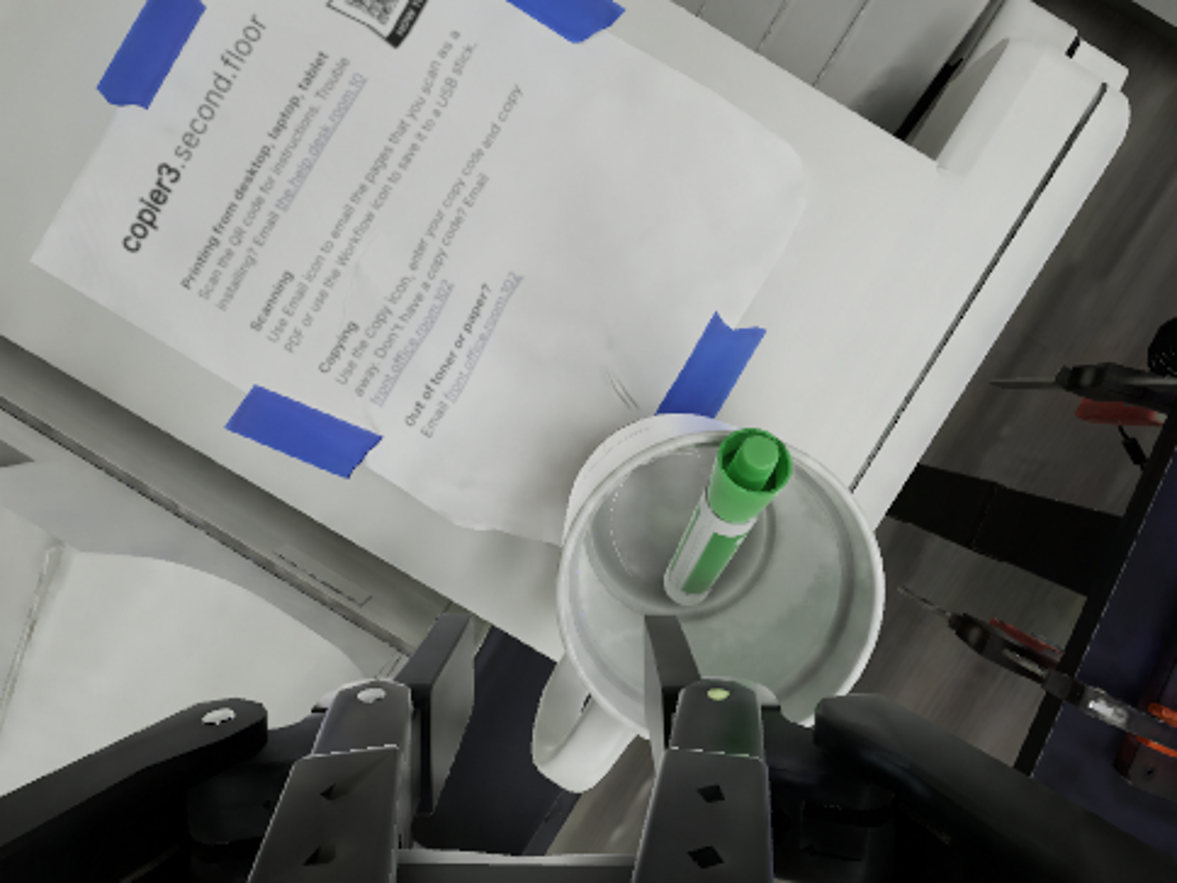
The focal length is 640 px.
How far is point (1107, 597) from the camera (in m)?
0.415
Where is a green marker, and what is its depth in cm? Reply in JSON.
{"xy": [689, 589], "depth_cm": 23.4}
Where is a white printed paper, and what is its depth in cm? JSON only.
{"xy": [550, 251], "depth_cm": 27.9}
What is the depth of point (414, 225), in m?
0.279
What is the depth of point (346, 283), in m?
0.281
